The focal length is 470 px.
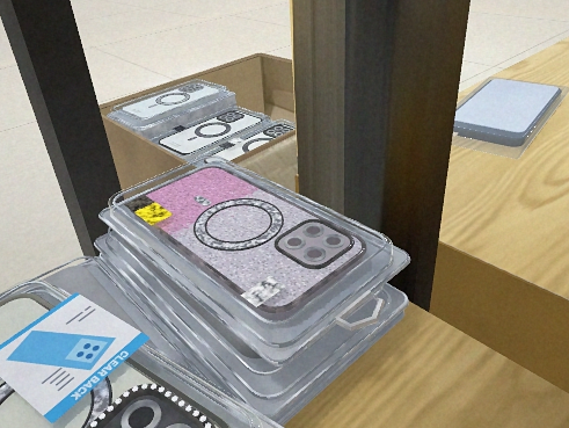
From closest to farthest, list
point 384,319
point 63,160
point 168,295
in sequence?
1. point 384,319
2. point 168,295
3. point 63,160

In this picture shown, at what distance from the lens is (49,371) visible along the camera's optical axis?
0.203 metres

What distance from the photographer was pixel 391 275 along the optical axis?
25.9 centimetres

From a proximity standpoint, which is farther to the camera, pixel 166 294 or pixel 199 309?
pixel 166 294

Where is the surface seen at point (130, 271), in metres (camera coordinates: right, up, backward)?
(-0.097, -0.036, -0.298)

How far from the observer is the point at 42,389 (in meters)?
0.196

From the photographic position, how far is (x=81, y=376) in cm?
20.1

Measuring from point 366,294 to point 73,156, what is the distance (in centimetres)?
37.2

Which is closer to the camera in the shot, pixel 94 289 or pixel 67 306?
pixel 67 306

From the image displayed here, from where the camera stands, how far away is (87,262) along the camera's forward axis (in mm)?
329

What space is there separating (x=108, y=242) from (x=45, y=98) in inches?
8.39

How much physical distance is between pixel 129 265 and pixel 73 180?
24.6 centimetres

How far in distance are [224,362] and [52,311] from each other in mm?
88

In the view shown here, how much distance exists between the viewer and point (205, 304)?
0.248 meters

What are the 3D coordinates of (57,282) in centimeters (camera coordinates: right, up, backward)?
(-14.3, -4.3, -29.8)

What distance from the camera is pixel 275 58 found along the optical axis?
90.3 cm

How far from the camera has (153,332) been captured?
27.3cm
